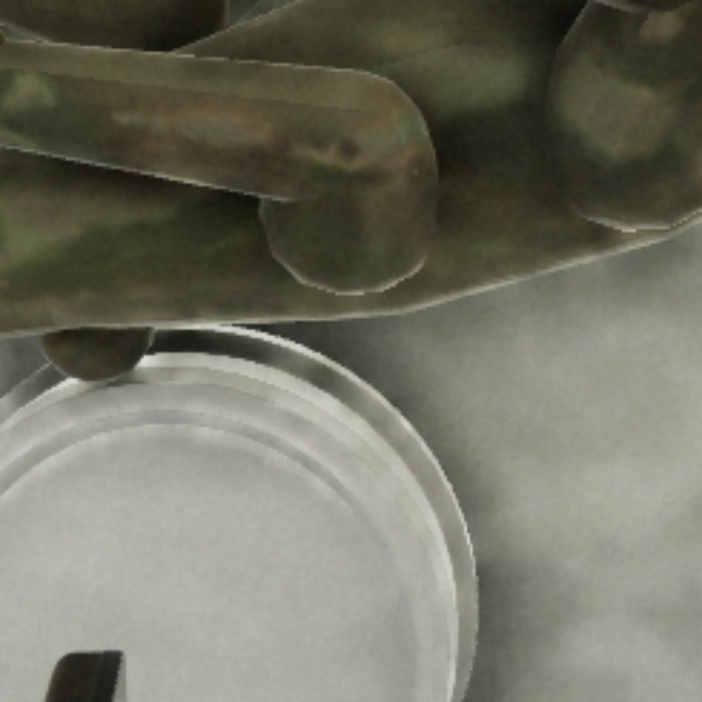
Please report the distance between the lens and pixel (x=434, y=53). Measure in cm.
Answer:
17.9 cm
Could you estimate how far pixel (x=219, y=273) is from the camera (cm)?
Answer:
18.9 cm
Please compare pixel (x=628, y=95) and pixel (x=399, y=385) and say which is nearer to the camera.
Answer:
Pixel (x=628, y=95)
In the actual world, pixel (x=628, y=95) is how far from pixel (x=179, y=442) (cm)?
Answer:
8.0 cm
What's the distance from my viewpoint to pixel (x=133, y=110) (cm)?
Answer:
17.1 cm
What distance separates pixel (x=179, y=442) from the camera (cm)?
Answer:
21.4 cm
From where this photo was taken, how far away is pixel (x=41, y=250) (cm)?
Answer:
19.1 cm
